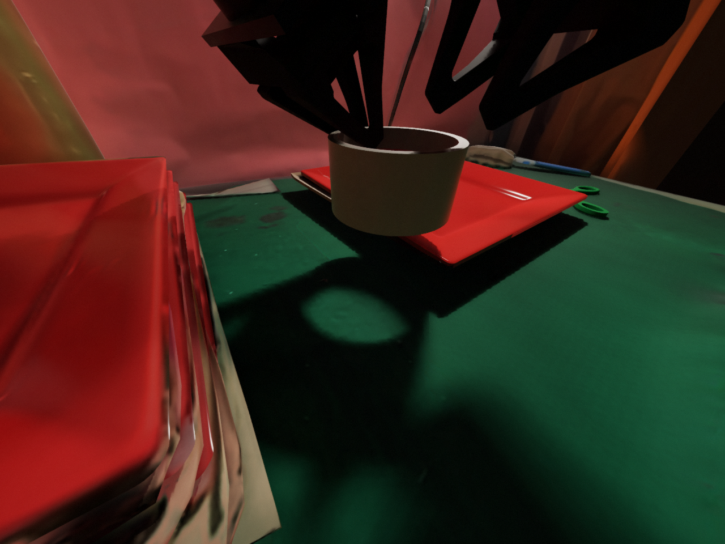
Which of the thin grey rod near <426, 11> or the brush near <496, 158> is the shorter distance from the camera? The thin grey rod
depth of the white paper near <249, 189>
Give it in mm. Around 338 mm
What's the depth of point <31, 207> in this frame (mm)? Around 158 mm
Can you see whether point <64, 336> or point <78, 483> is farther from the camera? Point <64, 336>
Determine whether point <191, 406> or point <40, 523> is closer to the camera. Point <40, 523>
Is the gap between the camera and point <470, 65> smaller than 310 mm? Yes
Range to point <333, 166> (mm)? Around 148 mm
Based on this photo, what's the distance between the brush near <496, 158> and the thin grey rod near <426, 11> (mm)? Around 275 mm
